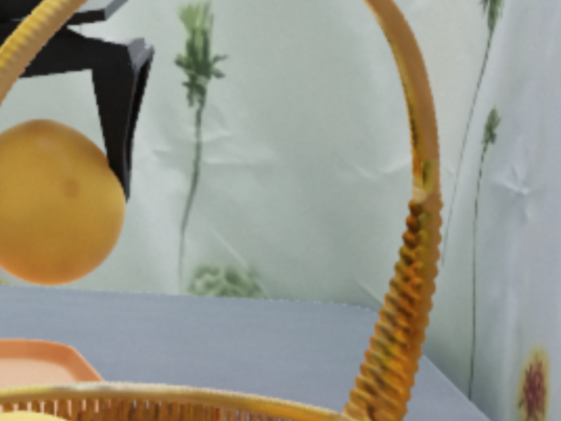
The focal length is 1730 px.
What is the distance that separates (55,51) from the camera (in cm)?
80.9

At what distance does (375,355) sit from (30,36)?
0.233 m

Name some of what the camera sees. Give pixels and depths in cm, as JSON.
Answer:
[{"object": "citrus fruit", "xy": [36, 200], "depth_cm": 80.8}]

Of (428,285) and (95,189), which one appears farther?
(95,189)

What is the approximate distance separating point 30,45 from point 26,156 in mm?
281

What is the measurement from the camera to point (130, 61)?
80.7 cm

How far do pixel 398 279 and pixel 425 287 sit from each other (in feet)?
0.049

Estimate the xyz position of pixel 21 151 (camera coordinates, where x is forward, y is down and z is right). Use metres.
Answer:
(0.816, -0.028, -0.122)

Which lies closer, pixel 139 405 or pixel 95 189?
pixel 139 405

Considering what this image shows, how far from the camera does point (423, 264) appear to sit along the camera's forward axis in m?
0.691

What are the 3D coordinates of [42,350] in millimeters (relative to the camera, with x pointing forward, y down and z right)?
(1105, 90, -153)

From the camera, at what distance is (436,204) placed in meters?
0.688

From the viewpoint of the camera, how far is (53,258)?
82.1 centimetres

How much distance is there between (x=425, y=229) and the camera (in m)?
0.691

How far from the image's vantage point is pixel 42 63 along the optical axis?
810 millimetres

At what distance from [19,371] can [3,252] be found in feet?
0.860

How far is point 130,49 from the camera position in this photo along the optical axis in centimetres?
81.0
